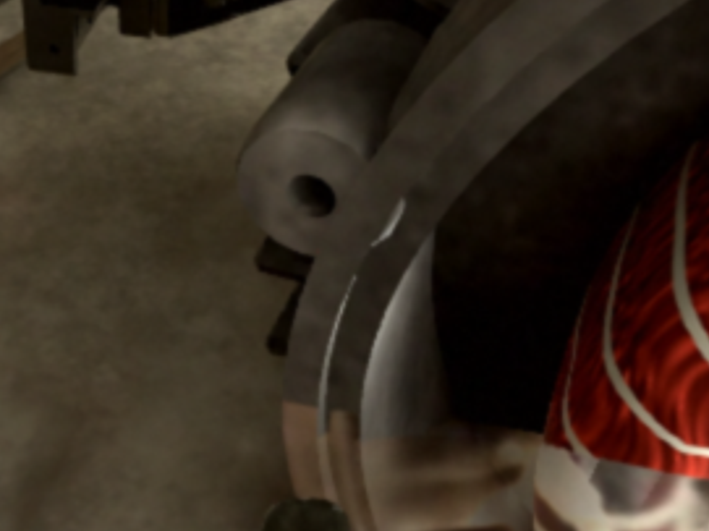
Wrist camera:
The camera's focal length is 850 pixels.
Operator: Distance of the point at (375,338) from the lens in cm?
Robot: approx. 10.9 cm
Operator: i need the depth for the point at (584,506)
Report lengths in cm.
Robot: approx. 11.9 cm
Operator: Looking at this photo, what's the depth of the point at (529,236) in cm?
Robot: approx. 13.9 cm
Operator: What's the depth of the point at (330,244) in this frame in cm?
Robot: approx. 9.7 cm
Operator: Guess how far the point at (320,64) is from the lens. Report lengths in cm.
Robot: approx. 9.9 cm
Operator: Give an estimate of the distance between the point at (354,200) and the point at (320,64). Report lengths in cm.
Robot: approx. 1.9 cm
